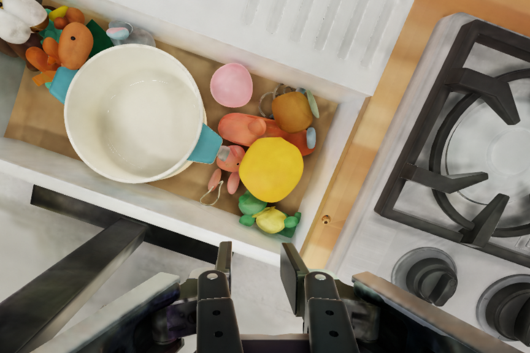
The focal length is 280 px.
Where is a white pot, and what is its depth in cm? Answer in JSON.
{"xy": [122, 140], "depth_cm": 30.6}
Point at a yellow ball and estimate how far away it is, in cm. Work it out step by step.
Pixel: (267, 157)
Edges: (253, 195), (289, 142)
Apparent size = √((289 - 253)² + (195 - 142)²) = 64 px
Real size ≈ 6.2 cm
Distance = focal length · real size / apparent size = 280 · 6.2 / 64 = 27.1 cm
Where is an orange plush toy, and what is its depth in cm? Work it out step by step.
Pixel: (77, 45)
Edges: (47, 37), (80, 67)
Apparent size = √((80 - 47)² + (67 - 37)²) = 45 px
Real size ≈ 3.8 cm
Distance = focal length · real size / apparent size = 280 · 3.8 / 45 = 23.6 cm
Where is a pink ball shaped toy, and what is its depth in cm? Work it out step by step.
Pixel: (234, 83)
Edges: (231, 63), (231, 107)
Apparent size = 107 - 63 = 44 px
Real size ≈ 4.0 cm
Distance = focal length · real size / apparent size = 280 · 4.0 / 44 = 25.5 cm
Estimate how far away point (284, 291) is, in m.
0.881
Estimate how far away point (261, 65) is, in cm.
24.3
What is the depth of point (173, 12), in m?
0.203
